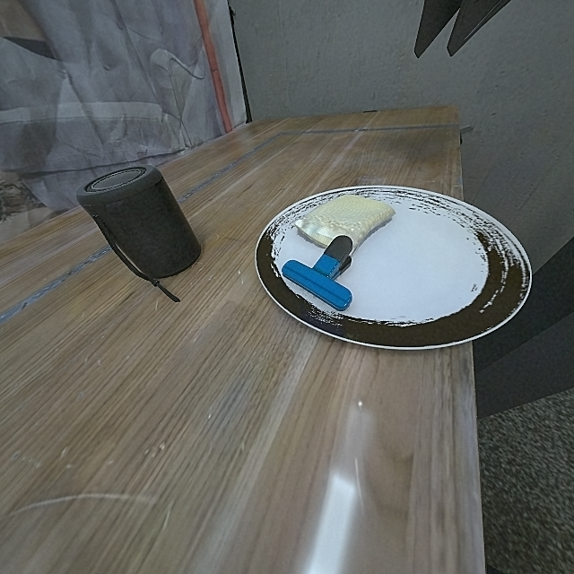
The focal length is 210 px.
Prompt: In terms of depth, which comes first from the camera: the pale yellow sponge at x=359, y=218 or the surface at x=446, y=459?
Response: the surface at x=446, y=459

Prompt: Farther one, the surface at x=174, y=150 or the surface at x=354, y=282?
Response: the surface at x=174, y=150

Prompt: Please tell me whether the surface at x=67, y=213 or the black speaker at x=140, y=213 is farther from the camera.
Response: the surface at x=67, y=213

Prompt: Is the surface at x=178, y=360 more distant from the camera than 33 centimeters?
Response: nope

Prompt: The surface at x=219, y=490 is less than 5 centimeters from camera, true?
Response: nope

